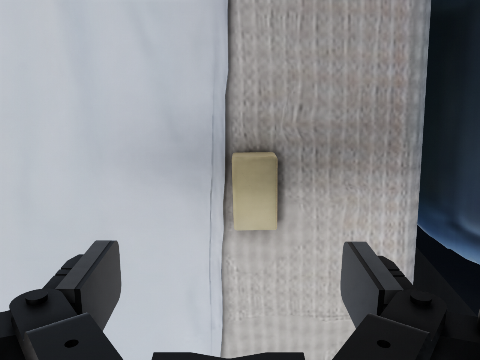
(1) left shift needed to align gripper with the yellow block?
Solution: no
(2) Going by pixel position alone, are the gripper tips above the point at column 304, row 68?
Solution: no
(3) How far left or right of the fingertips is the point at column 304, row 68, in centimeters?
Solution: right by 3.9 centimeters
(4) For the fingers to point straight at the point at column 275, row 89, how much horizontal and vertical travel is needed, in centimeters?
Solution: right by 2.4 centimeters, up by 5.7 centimeters
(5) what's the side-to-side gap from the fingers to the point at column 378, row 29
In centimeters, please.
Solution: right by 7.6 centimeters
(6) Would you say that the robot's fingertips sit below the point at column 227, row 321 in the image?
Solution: no
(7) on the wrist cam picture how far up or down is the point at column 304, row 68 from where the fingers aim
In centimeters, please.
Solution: up by 6.8 centimeters
